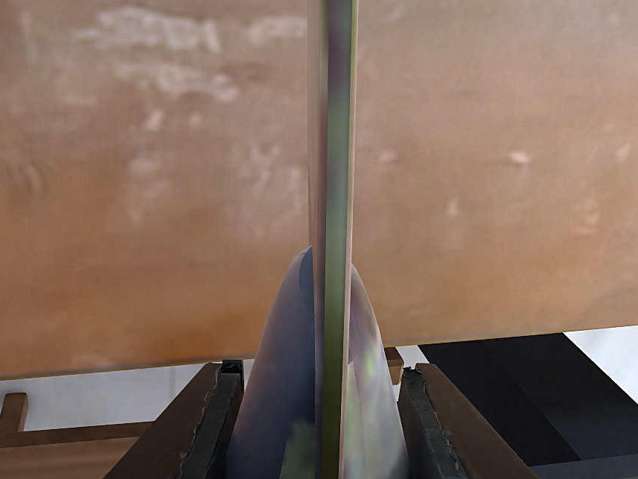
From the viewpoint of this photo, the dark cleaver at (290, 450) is 5.8 cm away.
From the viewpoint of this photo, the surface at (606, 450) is 33.7 cm away.
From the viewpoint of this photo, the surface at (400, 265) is 23.8 cm away.
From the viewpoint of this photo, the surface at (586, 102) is 23.1 cm away.
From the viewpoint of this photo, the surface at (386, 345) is 25.1 cm away.
